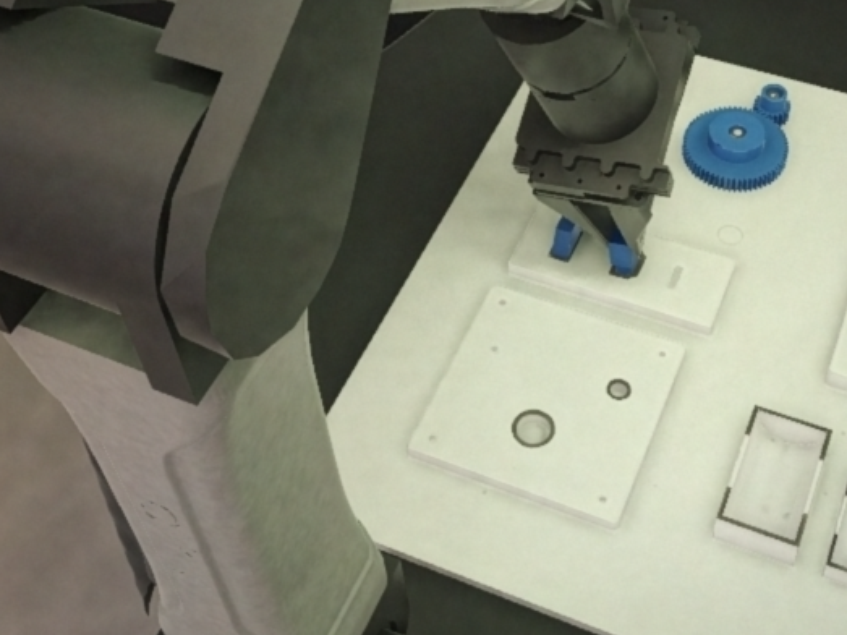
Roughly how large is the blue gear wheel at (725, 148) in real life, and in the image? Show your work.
Actual size ≈ 6.2 cm
Endpoints: (681, 144), (787, 154)
Size in pixels = √((787 − 681)² + (154 − 144)²) = 106 px
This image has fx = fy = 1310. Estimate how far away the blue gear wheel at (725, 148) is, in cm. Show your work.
Distance from the camera = focal length × actual size / size in pixels = 1310 × 6.2 / 106 = 76.6 cm
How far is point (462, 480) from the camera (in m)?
0.645
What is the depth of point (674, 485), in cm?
64.1
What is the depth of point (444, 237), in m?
0.749
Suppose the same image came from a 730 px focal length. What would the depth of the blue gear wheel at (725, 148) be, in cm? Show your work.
Distance from the camera = focal length × actual size / size in pixels = 730 × 6.2 / 106 = 42.7 cm
